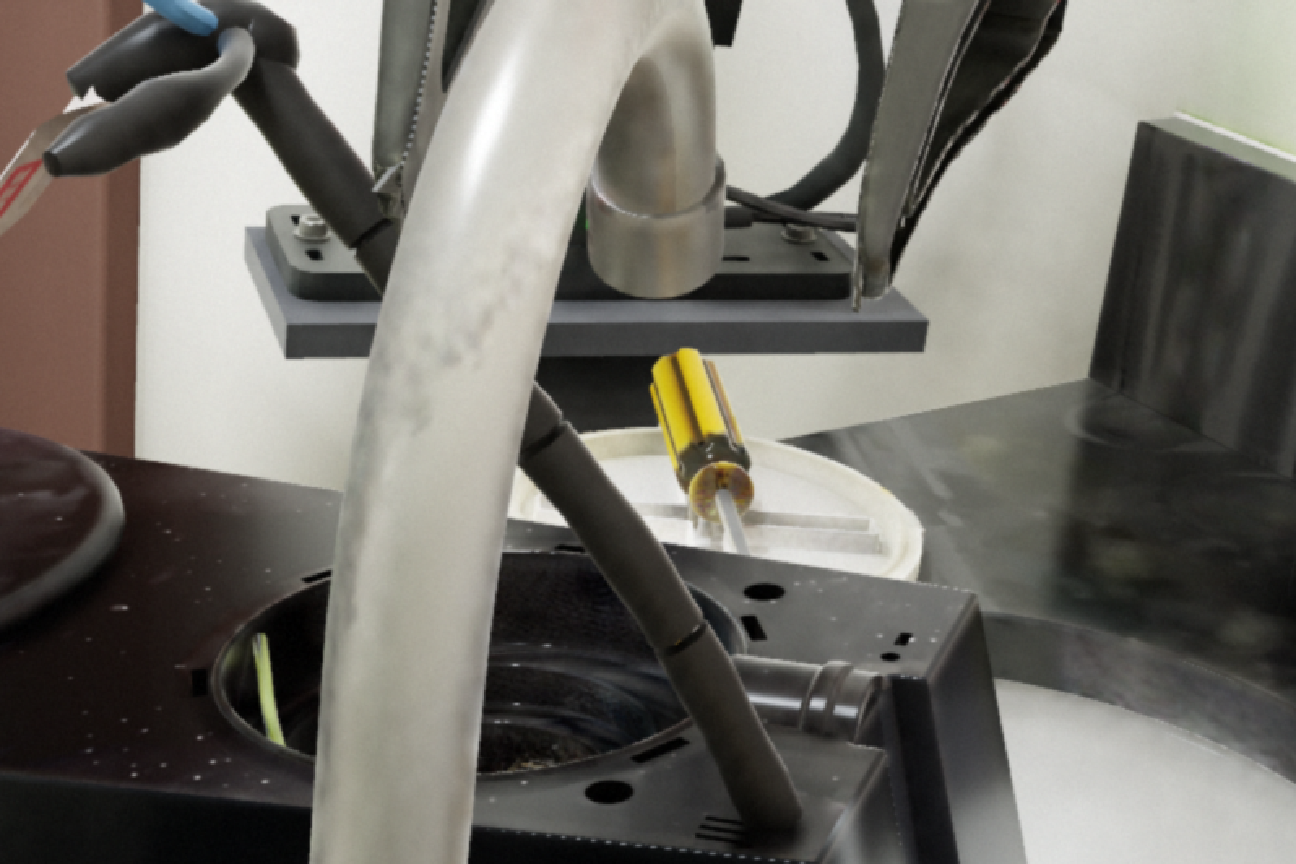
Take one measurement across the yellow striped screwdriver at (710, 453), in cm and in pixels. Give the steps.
Real size ≈ 2.2 cm
Endpoints: (672, 466), (745, 442)
Size in the image = √((745 - 672)² + (466 - 442)²) = 77 px
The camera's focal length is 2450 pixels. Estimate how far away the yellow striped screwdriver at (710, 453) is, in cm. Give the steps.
Depth = focal length × real size / size in the image = 2450 × 2.2 / 77 = 70.0 cm
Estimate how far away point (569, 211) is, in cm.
26.0
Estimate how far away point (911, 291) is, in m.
0.93
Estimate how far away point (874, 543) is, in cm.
67.5
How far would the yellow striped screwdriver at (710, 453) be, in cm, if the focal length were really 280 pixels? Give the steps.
Depth = focal length × real size / size in the image = 280 × 2.2 / 77 = 8.0 cm
